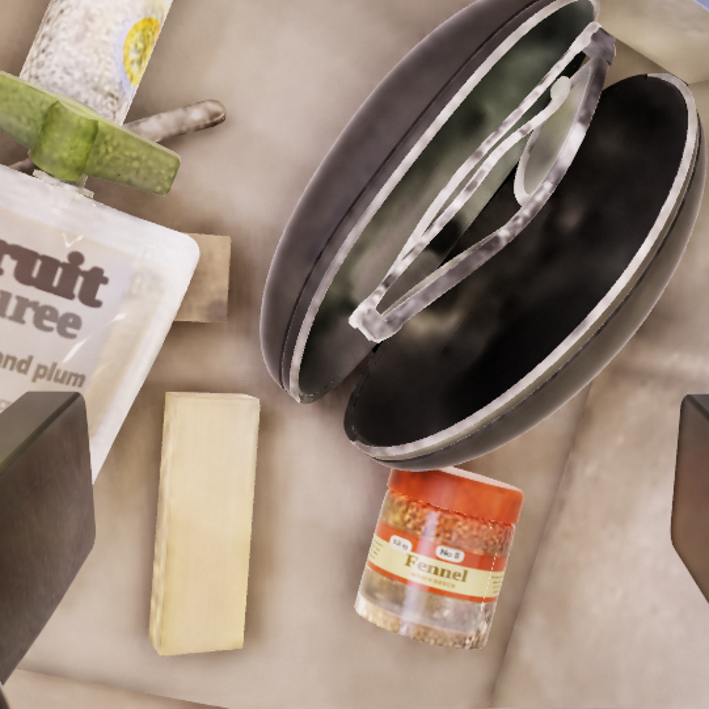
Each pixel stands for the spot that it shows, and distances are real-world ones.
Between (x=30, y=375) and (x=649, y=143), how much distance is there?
218 mm

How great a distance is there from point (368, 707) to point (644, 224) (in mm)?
188

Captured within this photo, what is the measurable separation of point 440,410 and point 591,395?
76 millimetres

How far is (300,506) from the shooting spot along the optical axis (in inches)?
12.21

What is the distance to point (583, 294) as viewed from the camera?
31.0cm

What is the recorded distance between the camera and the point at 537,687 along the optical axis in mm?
329

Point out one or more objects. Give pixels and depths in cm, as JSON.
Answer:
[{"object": "wooden block", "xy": [197, 613], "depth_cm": 28.2}, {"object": "small jar", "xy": [418, 549], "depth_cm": 28.8}, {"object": "glasses", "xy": [547, 138], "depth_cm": 31.8}]

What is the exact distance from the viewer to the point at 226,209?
0.959 feet

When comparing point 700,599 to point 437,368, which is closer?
point 700,599

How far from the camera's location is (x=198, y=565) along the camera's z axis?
0.28 m

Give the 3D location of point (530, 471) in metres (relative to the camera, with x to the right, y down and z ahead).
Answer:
(0.065, 0.043, 0.348)

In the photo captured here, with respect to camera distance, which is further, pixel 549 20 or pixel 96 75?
pixel 549 20

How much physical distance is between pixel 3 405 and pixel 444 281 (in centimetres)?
12.2

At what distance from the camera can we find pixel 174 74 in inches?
11.12

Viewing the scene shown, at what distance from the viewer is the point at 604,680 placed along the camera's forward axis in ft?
1.00

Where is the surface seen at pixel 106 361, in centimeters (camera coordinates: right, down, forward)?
(-6.5, 0.2, 25.2)

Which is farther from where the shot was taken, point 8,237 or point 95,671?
point 95,671

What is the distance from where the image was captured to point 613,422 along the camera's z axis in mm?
340
